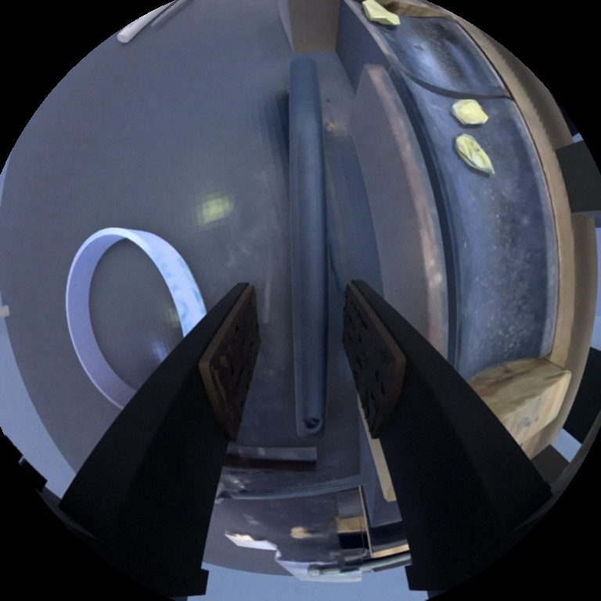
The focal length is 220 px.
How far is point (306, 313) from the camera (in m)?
0.08
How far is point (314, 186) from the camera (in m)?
0.07
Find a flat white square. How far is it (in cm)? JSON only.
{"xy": [241, 538], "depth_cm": 13.2}
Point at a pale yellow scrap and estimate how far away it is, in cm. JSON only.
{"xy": [472, 151], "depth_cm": 4.8}
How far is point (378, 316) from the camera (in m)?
0.05
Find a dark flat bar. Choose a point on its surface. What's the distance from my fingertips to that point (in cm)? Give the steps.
Where the fingertips would meet: pixel (301, 315), depth ≈ 8.1 cm
Dark flat bar: pixel (303, 173), depth ≈ 7.2 cm
Ahead = object depth - fingertip depth = 7.2 - 8.1 = -0.9 cm
Right of the fingertips ≈ 0.1 cm
Down from the fingertips ≈ -5.1 cm
Straight-line distance = √(ahead² + right² + down²) = √((-0.9)² + 0.1² + (-5.1)²) = 5.2 cm
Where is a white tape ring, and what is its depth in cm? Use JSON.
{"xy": [177, 282], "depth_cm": 7.9}
